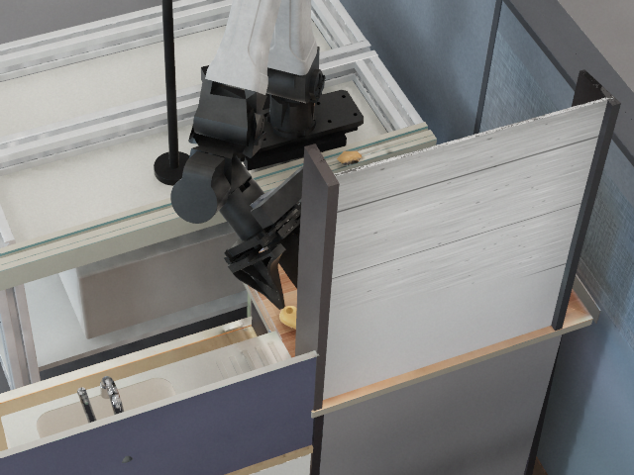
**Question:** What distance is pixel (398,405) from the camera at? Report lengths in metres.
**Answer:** 1.81

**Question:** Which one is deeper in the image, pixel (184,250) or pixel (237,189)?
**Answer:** pixel (184,250)

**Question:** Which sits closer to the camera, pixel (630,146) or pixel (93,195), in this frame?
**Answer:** pixel (630,146)

